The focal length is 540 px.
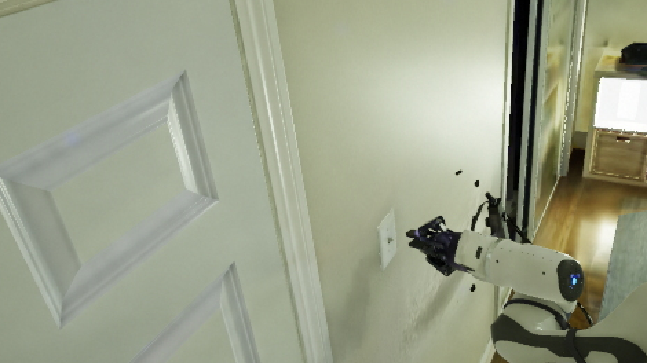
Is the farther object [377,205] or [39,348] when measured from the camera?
[377,205]

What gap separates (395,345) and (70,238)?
107.2cm

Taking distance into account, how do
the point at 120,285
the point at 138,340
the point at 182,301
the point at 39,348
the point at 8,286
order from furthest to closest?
the point at 182,301, the point at 138,340, the point at 120,285, the point at 39,348, the point at 8,286

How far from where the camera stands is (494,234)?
106.5 cm

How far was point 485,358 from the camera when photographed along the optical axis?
2.44 metres

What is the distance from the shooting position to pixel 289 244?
0.89 meters

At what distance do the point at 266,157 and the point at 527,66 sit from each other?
85.20 inches

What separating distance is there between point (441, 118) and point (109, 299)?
1061 mm

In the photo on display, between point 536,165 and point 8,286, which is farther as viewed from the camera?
point 536,165

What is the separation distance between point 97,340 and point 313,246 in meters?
0.42

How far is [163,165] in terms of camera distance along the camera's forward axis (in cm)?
62.8

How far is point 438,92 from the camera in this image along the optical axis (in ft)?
4.59

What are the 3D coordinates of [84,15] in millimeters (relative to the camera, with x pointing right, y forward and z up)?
(-230, 505, 160)

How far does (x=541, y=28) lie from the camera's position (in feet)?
8.43

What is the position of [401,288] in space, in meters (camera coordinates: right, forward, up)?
(0.198, 1.403, -0.272)

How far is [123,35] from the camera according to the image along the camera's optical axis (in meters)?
0.55

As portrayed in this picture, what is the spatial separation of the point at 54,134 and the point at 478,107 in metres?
1.46

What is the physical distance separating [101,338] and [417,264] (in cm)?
102.2

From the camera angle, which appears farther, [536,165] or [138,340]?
[536,165]

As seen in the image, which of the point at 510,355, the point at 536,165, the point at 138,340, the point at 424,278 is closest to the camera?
the point at 138,340

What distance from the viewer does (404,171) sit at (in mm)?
1286

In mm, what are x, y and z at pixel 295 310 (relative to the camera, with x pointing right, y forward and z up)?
(-51, 959, -226)

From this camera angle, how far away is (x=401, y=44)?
115.2 cm
